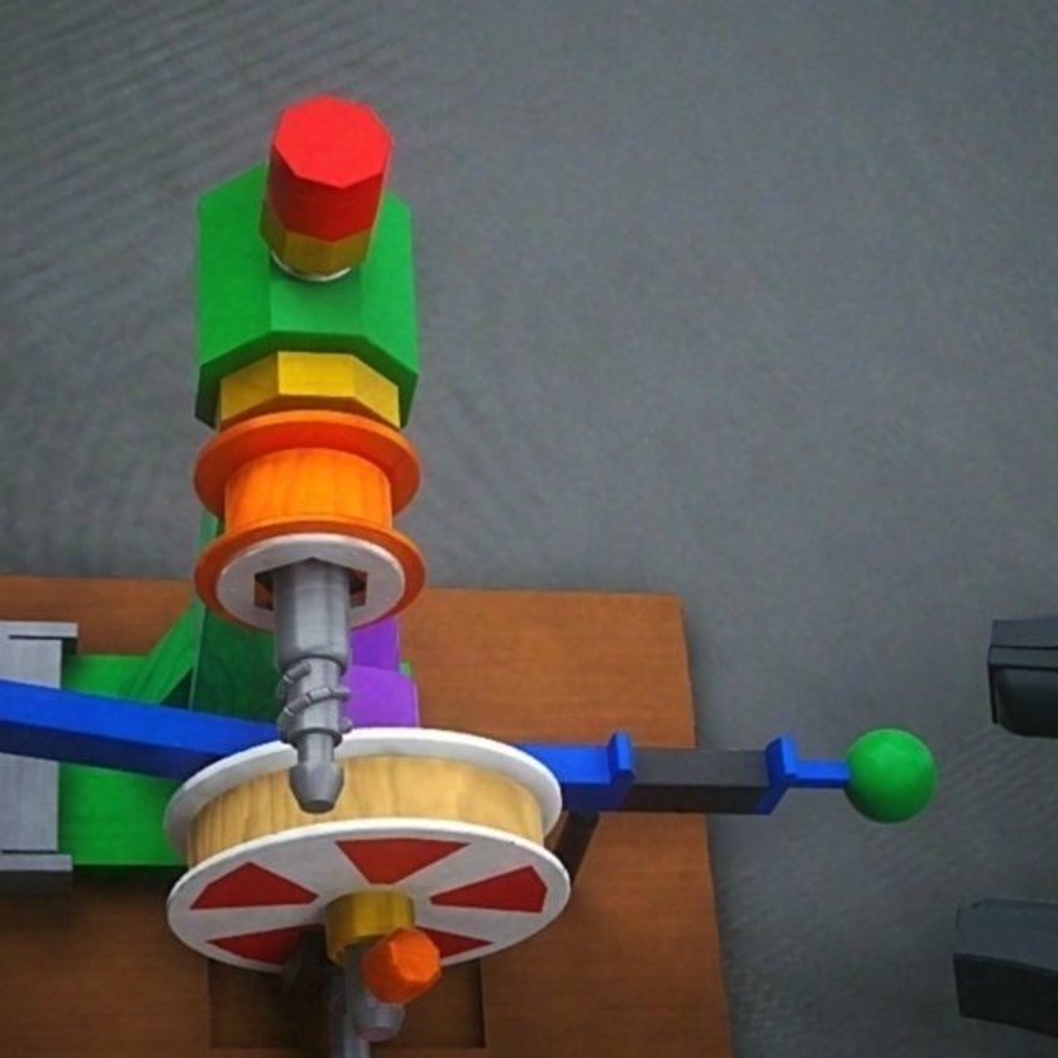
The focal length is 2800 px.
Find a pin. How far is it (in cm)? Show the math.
Pixel: (415, 967)
Edge pixels: (372, 992), (431, 941)
Size in the image = sqrt((431 - 372)**2 + (992 - 941)**2) = 78 px
Actual size ~ 1.3 cm
Distance = focal length * actual size / size in the image = 2800 * 1.3 / 78 = 46.7 cm
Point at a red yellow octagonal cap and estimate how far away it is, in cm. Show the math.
Pixel: (311, 235)
Edge pixels: (307, 272), (340, 99)
Size in the image = sqrt((340 - 307)**2 + (272 - 99)**2) = 176 px
Actual size ~ 2.5 cm
Distance = focal length * actual size / size in the image = 2800 * 2.5 / 176 = 39.8 cm
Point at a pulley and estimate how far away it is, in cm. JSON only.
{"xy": [295, 511], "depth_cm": 39.3}
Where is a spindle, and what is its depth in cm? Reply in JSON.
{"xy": [313, 590], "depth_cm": 39.3}
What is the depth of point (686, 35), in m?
0.687
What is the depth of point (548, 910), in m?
0.509
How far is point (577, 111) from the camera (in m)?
0.668
